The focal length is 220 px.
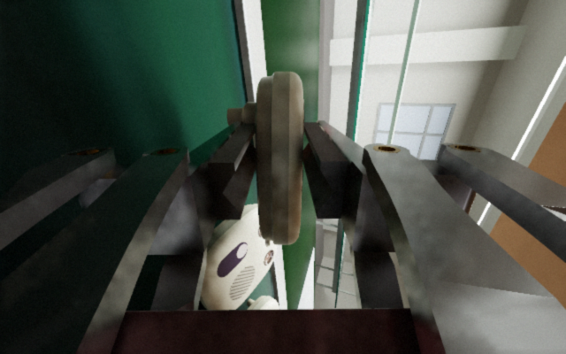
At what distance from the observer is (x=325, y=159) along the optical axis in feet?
0.21

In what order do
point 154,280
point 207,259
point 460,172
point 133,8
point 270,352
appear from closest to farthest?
point 270,352 → point 460,172 → point 133,8 → point 154,280 → point 207,259

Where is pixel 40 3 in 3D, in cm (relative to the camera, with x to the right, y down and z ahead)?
(-10.1, -7.3, 9.2)

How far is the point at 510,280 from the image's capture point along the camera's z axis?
18 mm

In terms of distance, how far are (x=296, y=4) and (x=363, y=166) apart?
1.261 ft

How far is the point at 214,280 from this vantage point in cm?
19.6

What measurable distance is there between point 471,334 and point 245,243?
0.22 meters

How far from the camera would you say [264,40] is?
25.9 centimetres

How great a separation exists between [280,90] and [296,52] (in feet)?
1.02

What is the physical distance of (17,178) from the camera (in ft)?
0.30

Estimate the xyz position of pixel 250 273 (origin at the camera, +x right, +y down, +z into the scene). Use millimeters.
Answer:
(-35, 104, 240)

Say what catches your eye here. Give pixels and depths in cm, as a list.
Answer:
- cream rounded-square casing (285,164): 10.5 cm

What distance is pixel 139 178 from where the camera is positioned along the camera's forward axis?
0.04m

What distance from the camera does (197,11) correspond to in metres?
0.17

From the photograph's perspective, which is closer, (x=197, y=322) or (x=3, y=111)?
(x=197, y=322)

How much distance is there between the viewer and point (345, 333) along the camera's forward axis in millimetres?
19

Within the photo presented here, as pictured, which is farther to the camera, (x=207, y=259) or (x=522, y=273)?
(x=207, y=259)

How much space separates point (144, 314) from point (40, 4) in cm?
14.2
